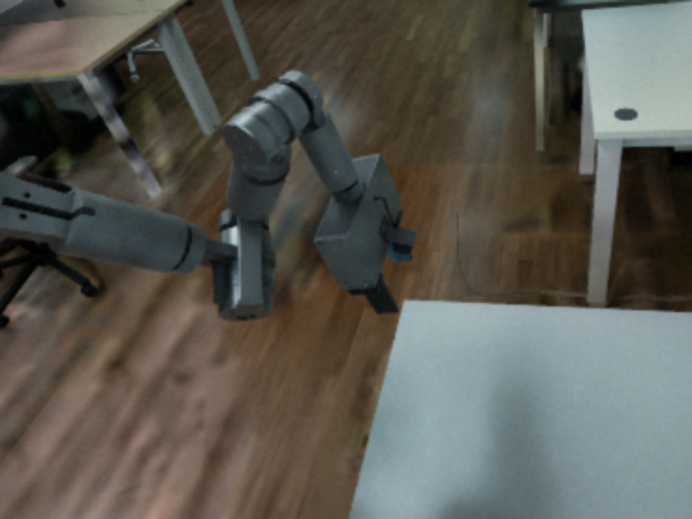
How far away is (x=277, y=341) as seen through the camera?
211.5cm

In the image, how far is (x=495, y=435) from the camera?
33.87 inches

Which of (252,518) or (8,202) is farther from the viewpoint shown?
(252,518)

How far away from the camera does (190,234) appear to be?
646mm

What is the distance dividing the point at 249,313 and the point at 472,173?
2.047 meters

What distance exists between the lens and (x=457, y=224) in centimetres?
230.2

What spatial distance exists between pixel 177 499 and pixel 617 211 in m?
1.912

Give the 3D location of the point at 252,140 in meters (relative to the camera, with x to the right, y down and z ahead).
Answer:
(-0.082, -0.110, 0.492)

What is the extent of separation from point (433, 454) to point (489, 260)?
136.1 centimetres

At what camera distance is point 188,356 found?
7.146ft

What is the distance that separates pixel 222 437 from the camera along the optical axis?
74.43 inches

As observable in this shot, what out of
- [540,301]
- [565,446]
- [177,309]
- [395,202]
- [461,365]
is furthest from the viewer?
[177,309]

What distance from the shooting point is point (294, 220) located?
261.3cm

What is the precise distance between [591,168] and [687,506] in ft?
6.158

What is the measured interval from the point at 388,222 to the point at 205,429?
58.78 inches

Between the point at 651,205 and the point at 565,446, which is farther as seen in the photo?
the point at 651,205

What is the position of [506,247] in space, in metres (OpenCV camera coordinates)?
(0.669, -0.054, 2.144)

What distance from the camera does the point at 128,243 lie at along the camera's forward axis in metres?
0.590

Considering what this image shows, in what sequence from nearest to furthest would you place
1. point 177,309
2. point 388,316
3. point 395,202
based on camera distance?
1. point 395,202
2. point 388,316
3. point 177,309

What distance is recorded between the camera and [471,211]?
92.52 inches

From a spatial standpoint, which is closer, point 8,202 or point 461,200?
point 8,202

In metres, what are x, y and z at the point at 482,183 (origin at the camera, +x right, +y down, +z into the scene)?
(0.657, -0.369, 2.469)

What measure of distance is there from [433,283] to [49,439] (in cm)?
144.6
